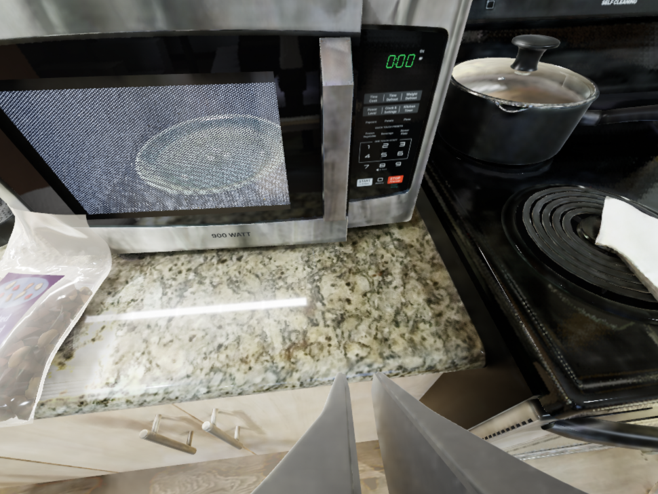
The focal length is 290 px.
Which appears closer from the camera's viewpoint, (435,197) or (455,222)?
(455,222)

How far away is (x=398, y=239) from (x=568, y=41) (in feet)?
1.76

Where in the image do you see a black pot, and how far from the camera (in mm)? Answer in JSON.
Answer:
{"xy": [511, 144], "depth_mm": 413}

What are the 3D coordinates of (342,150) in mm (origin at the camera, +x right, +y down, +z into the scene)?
(12, -85, 256)

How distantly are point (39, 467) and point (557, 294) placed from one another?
1.09 m

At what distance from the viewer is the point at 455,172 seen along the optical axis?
45.5cm

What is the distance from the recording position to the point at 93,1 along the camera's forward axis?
196 millimetres

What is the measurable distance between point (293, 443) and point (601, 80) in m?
1.14

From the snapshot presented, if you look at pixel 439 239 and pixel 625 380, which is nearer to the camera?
pixel 625 380

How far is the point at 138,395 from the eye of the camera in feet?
0.97

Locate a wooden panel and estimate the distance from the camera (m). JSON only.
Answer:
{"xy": [17, 473], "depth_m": 0.678}

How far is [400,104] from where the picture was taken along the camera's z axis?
0.30 metres

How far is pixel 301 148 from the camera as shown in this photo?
289mm

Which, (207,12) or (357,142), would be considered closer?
(207,12)

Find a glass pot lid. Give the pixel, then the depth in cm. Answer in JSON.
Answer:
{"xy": [507, 86], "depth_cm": 40.0}

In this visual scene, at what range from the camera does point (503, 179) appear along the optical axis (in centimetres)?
44.2

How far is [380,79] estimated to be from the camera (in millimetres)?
276

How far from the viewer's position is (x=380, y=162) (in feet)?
1.13

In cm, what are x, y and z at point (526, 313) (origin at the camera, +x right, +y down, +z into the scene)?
(19.5, 6.6, 28.4)

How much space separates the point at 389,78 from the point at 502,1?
0.40 m
